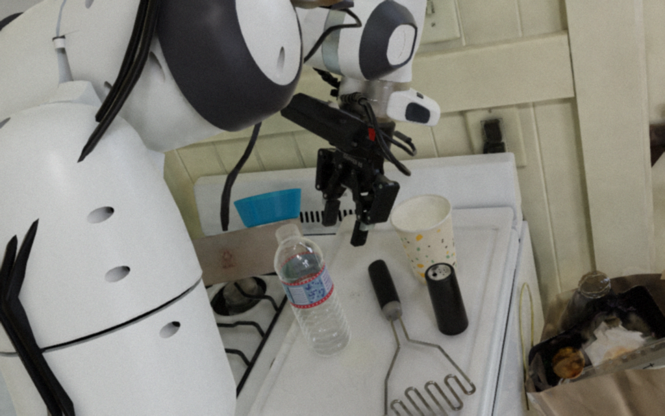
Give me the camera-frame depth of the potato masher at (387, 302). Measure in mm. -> 932 mm
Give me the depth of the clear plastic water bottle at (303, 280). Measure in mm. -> 843 mm
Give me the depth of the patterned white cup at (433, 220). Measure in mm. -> 989 mm
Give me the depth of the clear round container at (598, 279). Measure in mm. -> 1074 mm
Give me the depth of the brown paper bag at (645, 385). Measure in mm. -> 854 mm
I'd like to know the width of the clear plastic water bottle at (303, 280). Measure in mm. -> 61 mm
